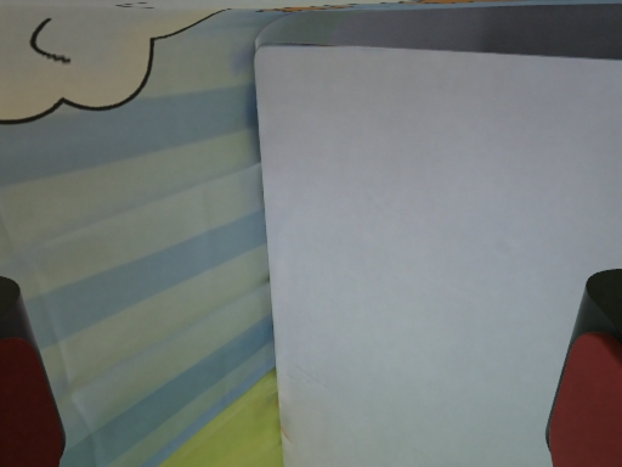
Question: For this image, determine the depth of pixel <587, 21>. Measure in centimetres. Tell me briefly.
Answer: The camera sees pixel <587, 21> at a depth of 98 cm.

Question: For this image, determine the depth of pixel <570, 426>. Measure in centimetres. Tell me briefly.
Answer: The camera sees pixel <570, 426> at a depth of 8 cm.

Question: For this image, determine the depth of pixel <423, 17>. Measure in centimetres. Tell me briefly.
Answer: The camera sees pixel <423, 17> at a depth of 119 cm.

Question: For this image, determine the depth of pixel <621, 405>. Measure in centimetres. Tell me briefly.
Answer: The camera sees pixel <621, 405> at a depth of 7 cm.

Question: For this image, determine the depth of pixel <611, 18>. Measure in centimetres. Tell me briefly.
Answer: The camera sees pixel <611, 18> at a depth of 95 cm.

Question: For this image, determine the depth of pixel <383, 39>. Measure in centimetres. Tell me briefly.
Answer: The camera sees pixel <383, 39> at a depth of 128 cm.

